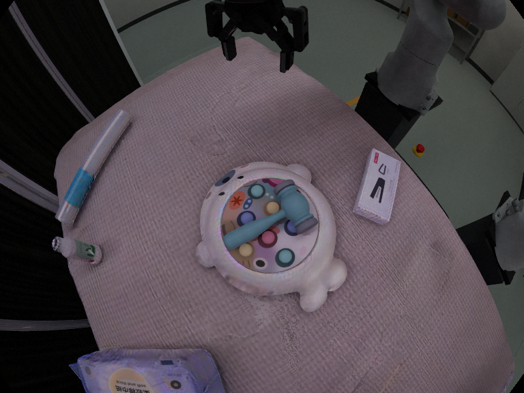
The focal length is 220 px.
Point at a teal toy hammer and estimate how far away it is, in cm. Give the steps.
Position in the image: (303, 220)
Endpoints: (230, 248), (306, 198)
Apparent size = √((306 - 230)² + (248 - 198)²) = 91 px
True size ≈ 11.7 cm
Distance from the camera = focal length · true size / apparent size = 220 · 11.7 / 91 = 28.3 cm
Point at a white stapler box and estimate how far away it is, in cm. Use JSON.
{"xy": [380, 171], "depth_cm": 34.6}
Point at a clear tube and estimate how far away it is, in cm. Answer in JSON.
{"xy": [112, 132], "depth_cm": 39.9}
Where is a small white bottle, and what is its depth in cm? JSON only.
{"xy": [84, 249], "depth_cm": 29.0}
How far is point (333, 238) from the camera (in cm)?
29.7
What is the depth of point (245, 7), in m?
0.199
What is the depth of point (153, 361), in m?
0.198
